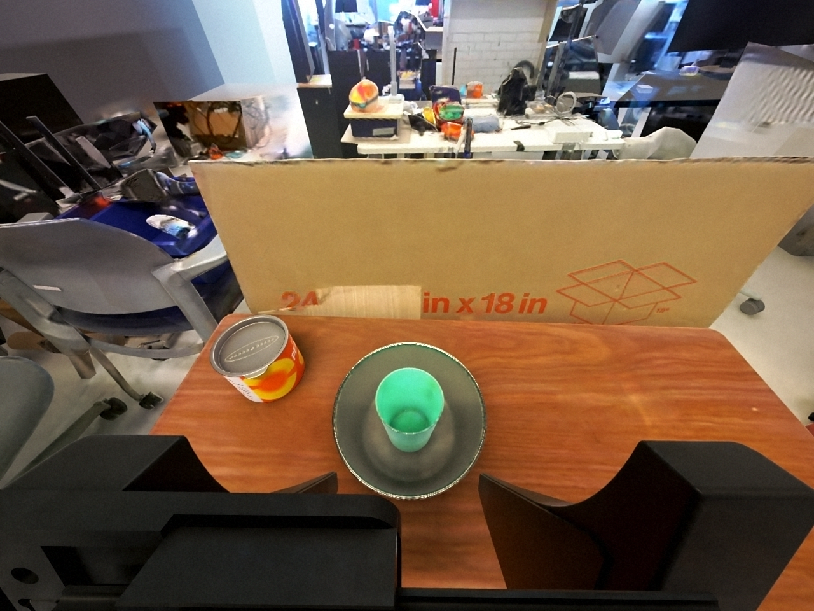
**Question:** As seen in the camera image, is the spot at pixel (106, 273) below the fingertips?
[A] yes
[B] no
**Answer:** [B]

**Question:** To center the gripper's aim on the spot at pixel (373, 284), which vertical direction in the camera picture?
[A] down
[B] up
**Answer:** [B]

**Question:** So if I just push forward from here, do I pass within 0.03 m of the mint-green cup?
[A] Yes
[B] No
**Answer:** [B]

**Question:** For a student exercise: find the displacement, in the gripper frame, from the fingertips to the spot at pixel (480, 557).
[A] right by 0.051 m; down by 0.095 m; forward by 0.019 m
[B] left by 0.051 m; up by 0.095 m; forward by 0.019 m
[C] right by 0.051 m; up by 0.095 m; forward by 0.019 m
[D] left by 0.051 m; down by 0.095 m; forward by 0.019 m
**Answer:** [A]

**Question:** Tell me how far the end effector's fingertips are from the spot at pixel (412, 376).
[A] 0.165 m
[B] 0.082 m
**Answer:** [B]

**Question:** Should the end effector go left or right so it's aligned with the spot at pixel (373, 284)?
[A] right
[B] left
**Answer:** [B]

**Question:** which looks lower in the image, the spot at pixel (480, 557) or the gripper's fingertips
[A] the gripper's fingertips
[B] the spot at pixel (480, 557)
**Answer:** [B]

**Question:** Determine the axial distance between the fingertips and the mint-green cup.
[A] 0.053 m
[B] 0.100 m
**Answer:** [B]

